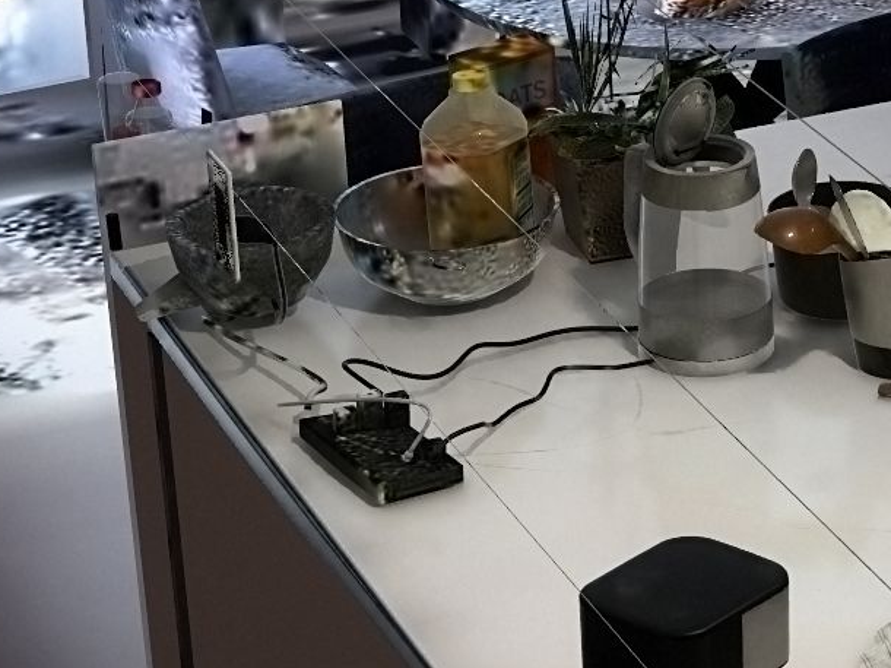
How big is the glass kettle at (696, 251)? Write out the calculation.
True span ≈ 31.3 cm
Edges: (678, 85), (709, 360)
Span in pixels = √((709 − 678)² + (360 − 85)²) = 277 px
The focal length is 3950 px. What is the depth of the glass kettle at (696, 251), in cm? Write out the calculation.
Distance = focal length × true span / span in pixels = 3950 × 31.3 / 277 = 446.3 cm
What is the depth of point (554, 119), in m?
4.65
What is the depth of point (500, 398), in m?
4.44
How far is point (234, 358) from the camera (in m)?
4.58
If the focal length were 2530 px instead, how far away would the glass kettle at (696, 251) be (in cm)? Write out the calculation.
Distance = focal length × true span / span in pixels = 2530 × 31.3 / 277 = 285.9 cm
